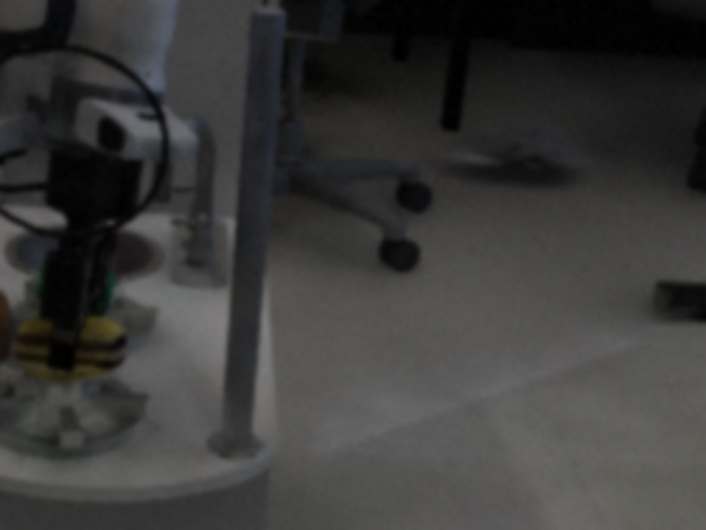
### If I drew a straight line from point <82, 405> to the yellow plush toy at <32, 357>, how long would it be?
That's roughly 7.1 centimetres.

### Of point <161, 259> and the yellow plush toy at <32, 357>, is the latter farther from the camera? Reply YES or NO.
NO

### Work out which of point <4, 9> and point <172, 396> is closer to the camera.
Point <4, 9>, it seems.

### Checking: how far is point <247, 452> from my camera right now?
115.4 centimetres or so.

### Please report the distance between the lens and point <35, 419>.
Its depth is about 116.1 centimetres.

### Depth reading at point <169, 433>?
Its depth is about 117.8 centimetres.

### distance from camera to point <82, 405>?
Depth: 118.4 centimetres.

### Compute the norm of the vector from point <247, 452> to point <35, 419>.
Close to 17.4 centimetres.

